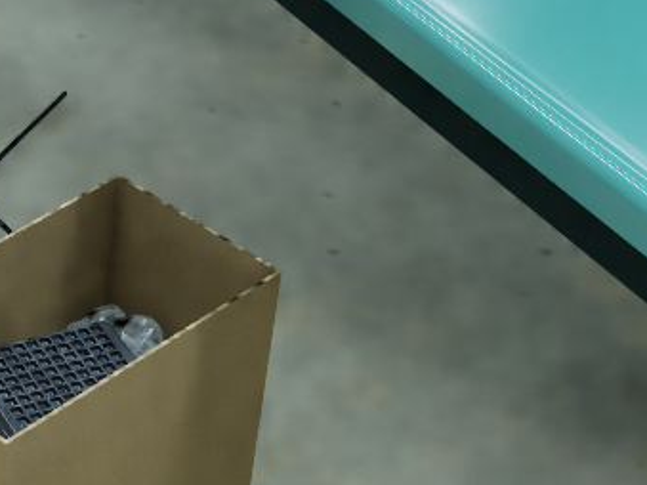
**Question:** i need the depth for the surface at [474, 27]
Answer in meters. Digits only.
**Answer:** 2.30

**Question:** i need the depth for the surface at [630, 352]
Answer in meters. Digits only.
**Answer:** 3.19

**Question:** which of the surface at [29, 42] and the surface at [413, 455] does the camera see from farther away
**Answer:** surface at [29, 42]

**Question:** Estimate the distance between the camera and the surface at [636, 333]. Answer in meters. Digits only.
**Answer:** 3.22

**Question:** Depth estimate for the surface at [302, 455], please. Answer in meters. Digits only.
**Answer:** 2.97

